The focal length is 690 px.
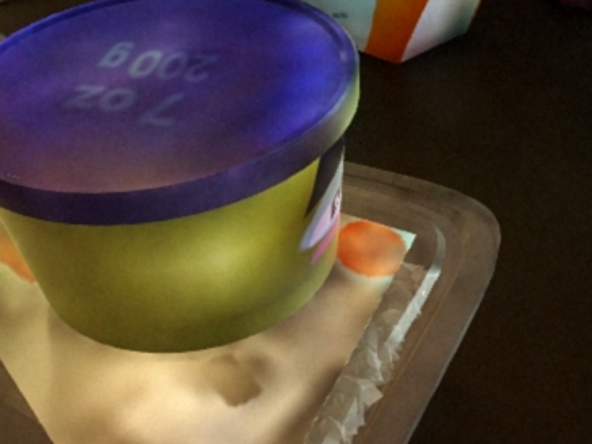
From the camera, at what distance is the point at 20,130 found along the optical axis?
143 mm

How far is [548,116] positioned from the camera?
0.334 m

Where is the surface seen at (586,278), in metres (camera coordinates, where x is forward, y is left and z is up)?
(0.269, -0.107, -0.021)

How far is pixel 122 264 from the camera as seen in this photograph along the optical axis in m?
0.147

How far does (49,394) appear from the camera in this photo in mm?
171

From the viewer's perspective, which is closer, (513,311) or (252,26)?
(252,26)

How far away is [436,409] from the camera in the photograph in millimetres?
235

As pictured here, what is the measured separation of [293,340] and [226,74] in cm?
7.0

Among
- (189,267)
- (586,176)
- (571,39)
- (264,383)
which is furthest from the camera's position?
(571,39)

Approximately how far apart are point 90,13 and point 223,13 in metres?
0.036

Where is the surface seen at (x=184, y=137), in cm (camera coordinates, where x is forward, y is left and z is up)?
(13.9, 2.3, 1.7)

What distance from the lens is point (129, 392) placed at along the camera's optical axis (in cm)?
17.1

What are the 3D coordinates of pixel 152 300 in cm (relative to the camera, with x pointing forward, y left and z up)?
(15.8, 3.3, -1.8)

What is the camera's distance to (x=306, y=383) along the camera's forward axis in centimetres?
17.1

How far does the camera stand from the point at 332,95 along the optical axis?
14.6cm

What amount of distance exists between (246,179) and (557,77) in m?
0.268

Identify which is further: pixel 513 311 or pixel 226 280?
pixel 513 311

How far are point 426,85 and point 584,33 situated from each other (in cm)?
9.5

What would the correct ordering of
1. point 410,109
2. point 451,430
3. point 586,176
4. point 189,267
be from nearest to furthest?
point 189,267, point 451,430, point 586,176, point 410,109

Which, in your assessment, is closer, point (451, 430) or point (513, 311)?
point (451, 430)

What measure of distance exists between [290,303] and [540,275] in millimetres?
130

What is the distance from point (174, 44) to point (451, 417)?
0.490 ft

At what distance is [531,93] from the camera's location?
1.137ft
